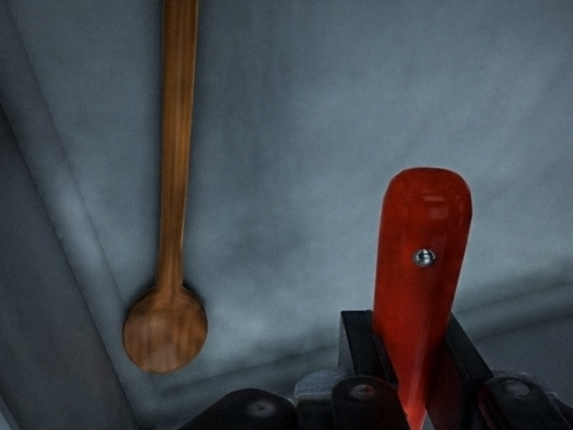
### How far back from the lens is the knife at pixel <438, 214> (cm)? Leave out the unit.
12.8

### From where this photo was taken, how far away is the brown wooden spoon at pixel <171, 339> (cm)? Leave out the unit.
36.1

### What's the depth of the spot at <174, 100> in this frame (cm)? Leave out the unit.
28.9

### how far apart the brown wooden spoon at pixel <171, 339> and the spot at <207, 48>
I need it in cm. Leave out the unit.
15.3

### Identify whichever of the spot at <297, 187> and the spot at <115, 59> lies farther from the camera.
spot at <297, 187>

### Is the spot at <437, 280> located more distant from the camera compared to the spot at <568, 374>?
nope

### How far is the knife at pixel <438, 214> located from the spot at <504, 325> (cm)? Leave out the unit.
29.3

